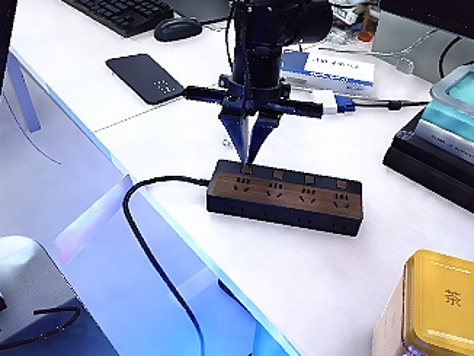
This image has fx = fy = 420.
Q1. Determine whether the power strip at pixel x=304, y=202 is narrower than 3 cm.
A) Yes
B) No
A1. B)

Q2. Which is nearer to us in this shot, the power strip at pixel x=304, y=202 or the dark rounded slab?
A) the power strip
B) the dark rounded slab
A2. A)

Q3. What is the real-world size of the power strip at pixel x=304, y=202 at its longest?
A) 67.5 cm
B) 37.5 cm
C) 121.5 cm
D) 20.9 cm
A3. D)

